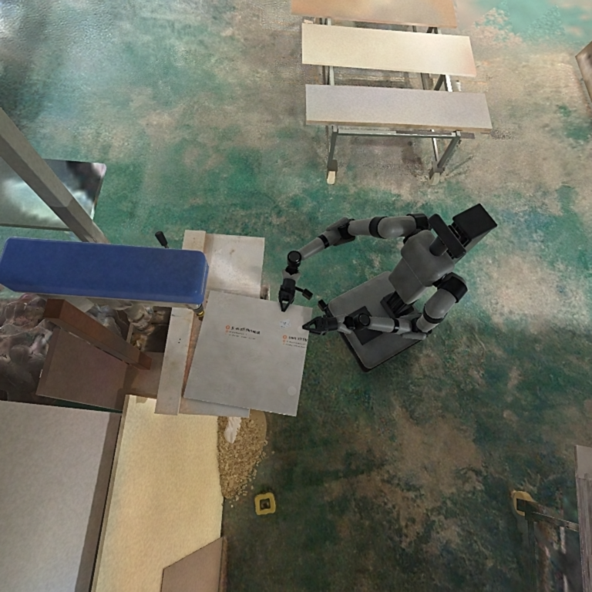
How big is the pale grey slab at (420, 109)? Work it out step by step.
Physical span ≈ 119.8 cm
Edges: (305, 104), (488, 112)
Span in pixels = sqrt((488 - 305)^2 + (112 - 104)^2) = 183 px
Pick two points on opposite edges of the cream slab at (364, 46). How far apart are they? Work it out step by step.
Physical span ≈ 119.6 cm
Edges: (302, 41), (472, 55)
Span in pixels = sqrt((472 - 302)^2 + (55 - 41)^2) = 171 px
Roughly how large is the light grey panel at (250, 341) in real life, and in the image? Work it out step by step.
Physical span ≈ 44.6 cm
Edges: (239, 406), (258, 298)
Span in pixels = sqrt((258 - 239)^2 + (406 - 298)^2) = 110 px
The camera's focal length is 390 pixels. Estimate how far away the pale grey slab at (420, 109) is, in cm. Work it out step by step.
Depth = focal length * physical span / span in pixels = 390 * 119.8 / 183 = 255.3 cm
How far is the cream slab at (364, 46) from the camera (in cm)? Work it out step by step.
Depth = focal length * physical span / span in pixels = 390 * 119.6 / 171 = 272.8 cm
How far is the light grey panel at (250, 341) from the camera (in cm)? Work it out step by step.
Depth = focal length * physical span / span in pixels = 390 * 44.6 / 110 = 158.1 cm
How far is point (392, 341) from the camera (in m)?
2.33
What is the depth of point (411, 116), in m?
2.49
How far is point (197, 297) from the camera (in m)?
1.20
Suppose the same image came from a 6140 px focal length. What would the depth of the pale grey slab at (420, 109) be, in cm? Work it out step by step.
Depth = focal length * physical span / span in pixels = 6140 * 119.8 / 183 = 4019.5 cm
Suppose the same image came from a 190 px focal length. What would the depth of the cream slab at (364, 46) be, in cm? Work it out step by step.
Depth = focal length * physical span / span in pixels = 190 * 119.6 / 171 = 132.9 cm
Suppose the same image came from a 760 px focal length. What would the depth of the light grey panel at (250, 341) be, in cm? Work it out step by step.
Depth = focal length * physical span / span in pixels = 760 * 44.6 / 110 = 308.1 cm
